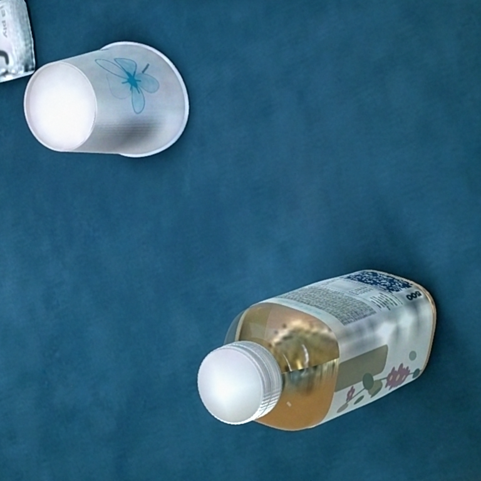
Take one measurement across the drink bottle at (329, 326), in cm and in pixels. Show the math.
True span ≈ 7.2 cm
Edges: (312, 283), (361, 405)
Apparent span = sqrt((361 - 312)^2 + (405 - 283)^2) = 131 px
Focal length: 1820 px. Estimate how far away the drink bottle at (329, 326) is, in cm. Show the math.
Depth = focal length * true span / apparent span = 1820 * 7.2 / 131 = 100.0 cm
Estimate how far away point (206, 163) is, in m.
1.105
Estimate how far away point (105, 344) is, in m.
1.165
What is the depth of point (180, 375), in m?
1.136
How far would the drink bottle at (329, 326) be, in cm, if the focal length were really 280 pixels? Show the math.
Depth = focal length * true span / apparent span = 280 * 7.2 / 131 = 15.4 cm
